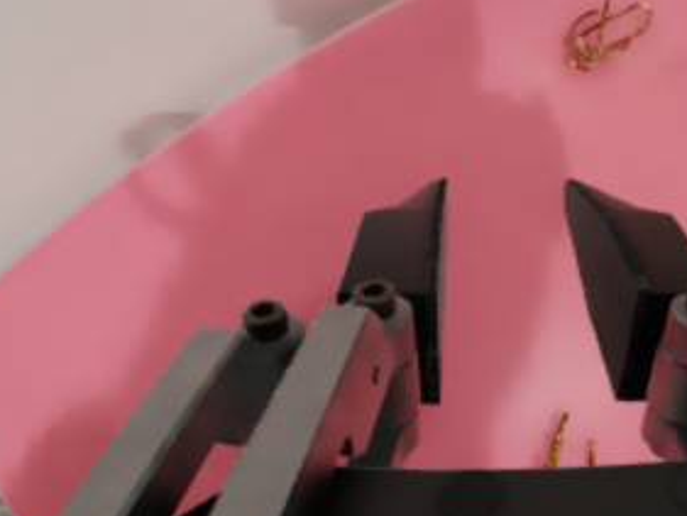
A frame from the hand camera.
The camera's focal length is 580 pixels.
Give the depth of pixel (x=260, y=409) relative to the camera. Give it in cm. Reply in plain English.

Measured from the camera, pixel (x=260, y=409) is 6.1 centimeters away.

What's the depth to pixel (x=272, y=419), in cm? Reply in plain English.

Pixel (x=272, y=419) has a depth from the camera of 4.5 centimeters.

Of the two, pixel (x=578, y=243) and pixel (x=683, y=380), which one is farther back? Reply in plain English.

In terms of distance to the camera, between pixel (x=578, y=243) and pixel (x=683, y=380) the larger belongs to pixel (x=578, y=243).

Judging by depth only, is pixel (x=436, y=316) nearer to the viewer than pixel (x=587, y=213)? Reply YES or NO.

YES.

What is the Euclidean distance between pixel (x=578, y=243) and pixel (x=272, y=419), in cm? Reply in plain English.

Pixel (x=578, y=243) and pixel (x=272, y=419) are 8.5 centimeters apart.

